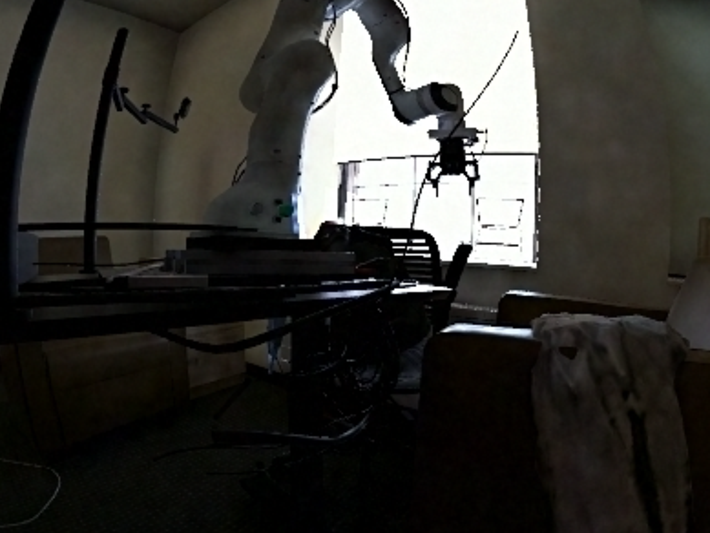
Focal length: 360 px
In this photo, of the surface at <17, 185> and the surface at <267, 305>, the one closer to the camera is the surface at <17, 185>.
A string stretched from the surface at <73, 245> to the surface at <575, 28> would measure 2514 mm.
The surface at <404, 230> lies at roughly 1339 mm from the camera.
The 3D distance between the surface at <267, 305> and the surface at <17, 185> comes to 269 mm.
